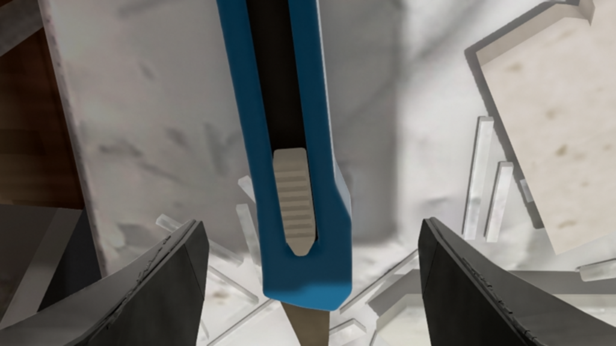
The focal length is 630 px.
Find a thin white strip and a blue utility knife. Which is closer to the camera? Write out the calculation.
Thin white strip: pixel (500, 207), depth ≈ 17.9 cm
Blue utility knife: pixel (267, 57), depth ≈ 14.0 cm
Compare the depths: 14.0 < 17.9
Closer to the camera: blue utility knife
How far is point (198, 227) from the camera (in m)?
0.142
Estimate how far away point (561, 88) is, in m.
0.144
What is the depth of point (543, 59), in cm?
14.0
